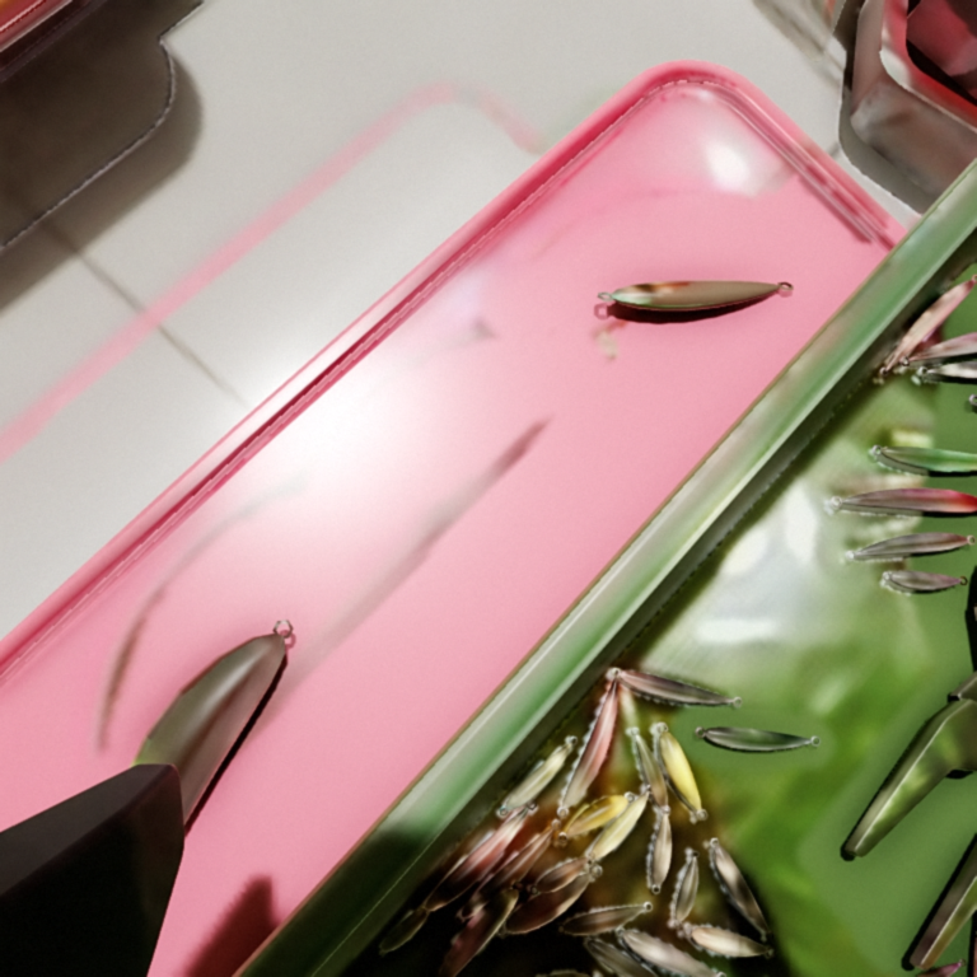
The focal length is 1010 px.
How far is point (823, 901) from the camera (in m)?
0.203
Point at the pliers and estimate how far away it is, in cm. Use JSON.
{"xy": [929, 757], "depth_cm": 20.3}
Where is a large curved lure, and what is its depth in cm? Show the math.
Position in the image: (194, 728)
Endpoints: (180, 687), (244, 726)
Apparent size = √((244 - 180)² + (726 - 687)²) = 75 px
Actual size ≈ 1.4 cm
Depth = focal length × actual size / apparent size = 1010 × 1.4 / 75 = 18.9 cm
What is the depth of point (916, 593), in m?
0.217
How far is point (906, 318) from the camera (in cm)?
22.8
